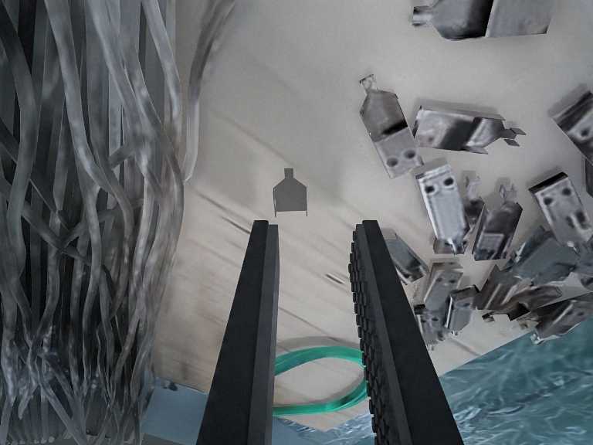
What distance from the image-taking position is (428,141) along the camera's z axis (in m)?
0.12

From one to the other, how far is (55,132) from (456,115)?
4.71 inches

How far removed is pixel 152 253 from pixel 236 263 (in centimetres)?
3.5

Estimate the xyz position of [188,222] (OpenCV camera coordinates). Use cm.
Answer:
(-4.3, 0.0, 14.4)

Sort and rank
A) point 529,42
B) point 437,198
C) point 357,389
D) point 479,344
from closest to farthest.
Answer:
point 529,42, point 437,198, point 479,344, point 357,389

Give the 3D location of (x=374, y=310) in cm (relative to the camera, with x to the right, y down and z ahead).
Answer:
(1.9, 2.1, 8.6)

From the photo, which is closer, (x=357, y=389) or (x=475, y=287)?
(x=475, y=287)

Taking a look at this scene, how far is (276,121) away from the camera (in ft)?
0.39

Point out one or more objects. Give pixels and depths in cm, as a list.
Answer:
- small metal clip (289,188): 13.3 cm
- plug shell (398,131): 11.4 cm
- green ring (306,357): 18.9 cm

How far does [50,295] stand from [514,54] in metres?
0.19

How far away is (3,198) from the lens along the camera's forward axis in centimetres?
10.6

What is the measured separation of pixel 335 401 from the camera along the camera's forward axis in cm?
23.5

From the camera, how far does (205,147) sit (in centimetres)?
12.3

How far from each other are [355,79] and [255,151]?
0.131 feet

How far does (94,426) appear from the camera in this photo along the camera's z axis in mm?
255

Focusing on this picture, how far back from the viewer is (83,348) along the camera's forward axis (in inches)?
7.11

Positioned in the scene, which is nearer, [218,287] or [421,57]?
[421,57]

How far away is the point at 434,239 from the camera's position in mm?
149
